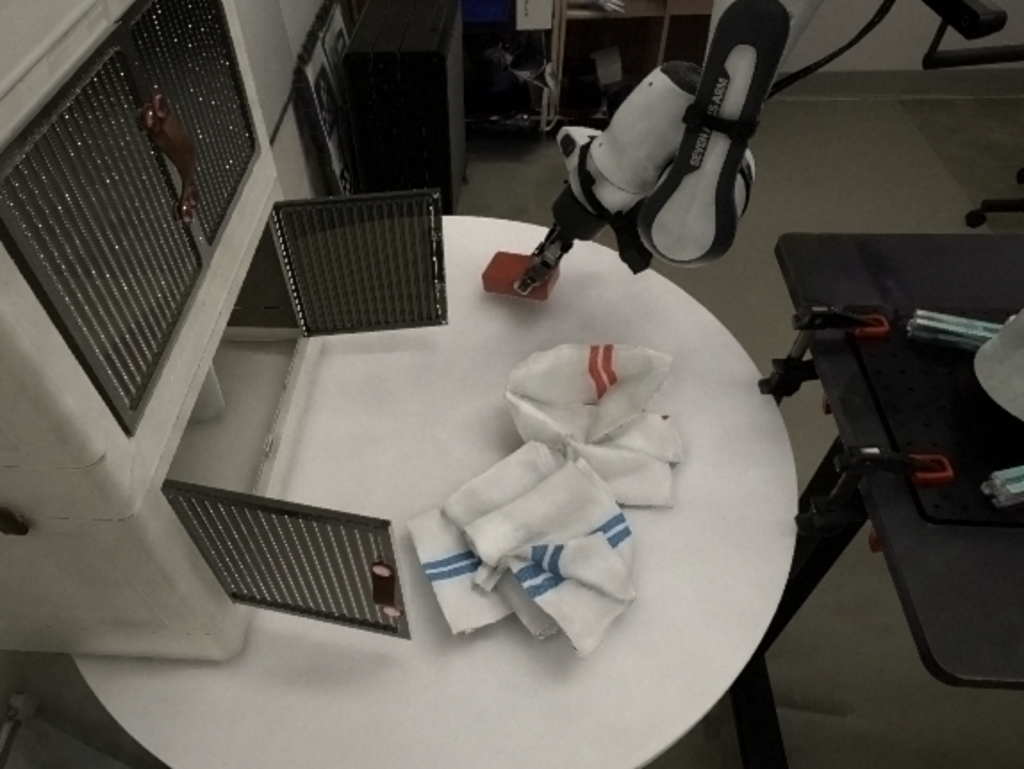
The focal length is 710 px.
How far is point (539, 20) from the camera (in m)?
2.31
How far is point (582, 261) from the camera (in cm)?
110.7
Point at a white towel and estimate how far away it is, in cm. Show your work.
Position in the image: (591, 537)
Endpoints: (518, 497), (604, 633)
Size in pixels = sqrt((604 - 518)^2 + (633 - 497)^2) = 161 px
True size ≈ 16.1 cm
Depth = focal length * true size / size in pixels = 710 * 16.1 / 161 = 71.0 cm
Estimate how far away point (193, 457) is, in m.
0.88
